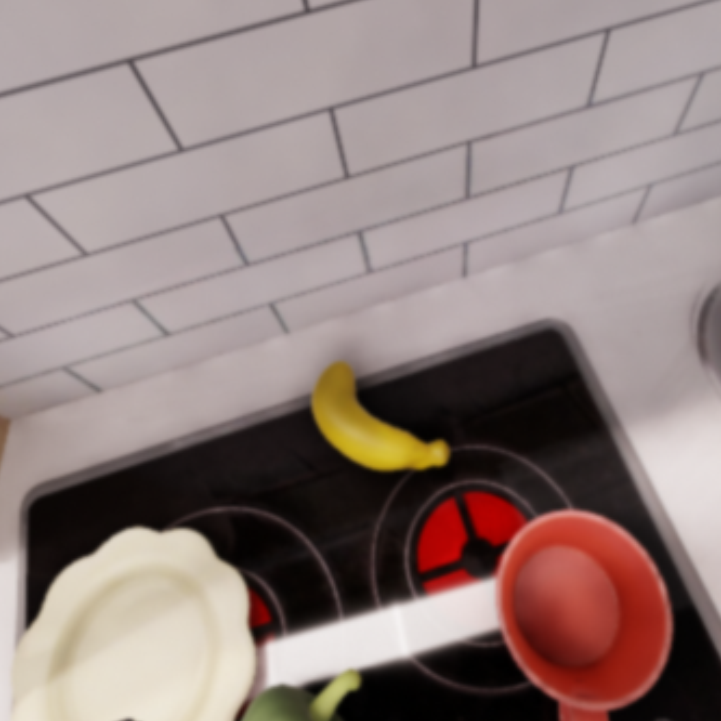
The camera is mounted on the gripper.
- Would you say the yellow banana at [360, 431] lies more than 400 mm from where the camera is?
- No
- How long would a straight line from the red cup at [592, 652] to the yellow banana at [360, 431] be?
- 121 mm
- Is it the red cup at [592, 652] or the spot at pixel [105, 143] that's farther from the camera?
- The red cup at [592, 652]
